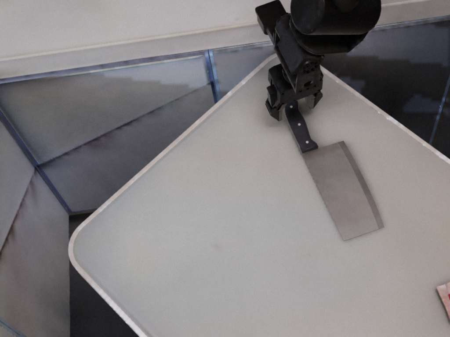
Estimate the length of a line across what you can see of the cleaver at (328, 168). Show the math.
Actual span ≈ 8.3 cm
Endpoints: (312, 176), (353, 157)
Span in pixels = √((353 − 312)² + (176 − 157)²) = 45 px
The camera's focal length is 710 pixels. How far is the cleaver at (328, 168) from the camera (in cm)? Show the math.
Depth = focal length × actual span / span in pixels = 710 × 8.3 / 45 = 131.0 cm
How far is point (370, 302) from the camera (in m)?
1.172
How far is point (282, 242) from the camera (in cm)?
123.4
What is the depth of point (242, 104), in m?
1.370
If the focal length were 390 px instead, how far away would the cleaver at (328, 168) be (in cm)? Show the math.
Depth = focal length × actual span / span in pixels = 390 × 8.3 / 45 = 71.9 cm
